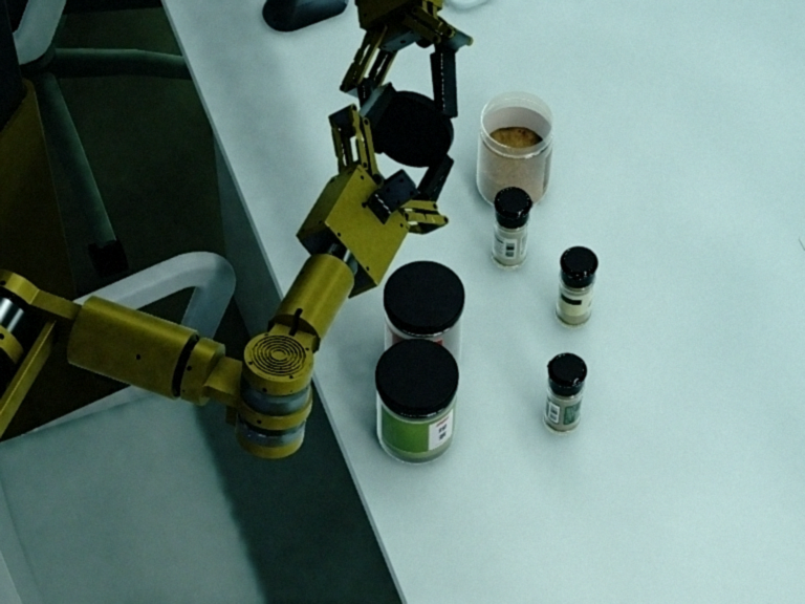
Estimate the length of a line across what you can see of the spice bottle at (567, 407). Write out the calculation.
Real size ≈ 3.8 cm
Edge pixels: (545, 405), (580, 409)
Apparent size = sqrt((580 - 545)^2 + (409 - 405)^2) = 35 px
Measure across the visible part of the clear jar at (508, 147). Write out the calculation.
Real size ≈ 8.2 cm
Edge pixels: (478, 146), (552, 150)
Apparent size = sqrt((552 - 478)^2 + (150 - 146)^2) = 74 px
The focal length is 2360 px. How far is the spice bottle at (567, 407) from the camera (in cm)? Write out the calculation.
Distance = focal length * real size / apparent size = 2360 * 3.8 / 35 = 256.2 cm
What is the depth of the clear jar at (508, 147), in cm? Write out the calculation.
Distance = focal length * real size / apparent size = 2360 * 8.2 / 74 = 261.5 cm
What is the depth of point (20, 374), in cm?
210.1
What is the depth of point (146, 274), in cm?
272.3
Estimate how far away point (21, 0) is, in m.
3.095
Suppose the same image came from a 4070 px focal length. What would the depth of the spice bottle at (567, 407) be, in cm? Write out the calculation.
Distance = focal length * real size / apparent size = 4070 * 3.8 / 35 = 441.9 cm
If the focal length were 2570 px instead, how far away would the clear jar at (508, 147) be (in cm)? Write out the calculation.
Distance = focal length * real size / apparent size = 2570 * 8.2 / 74 = 284.8 cm
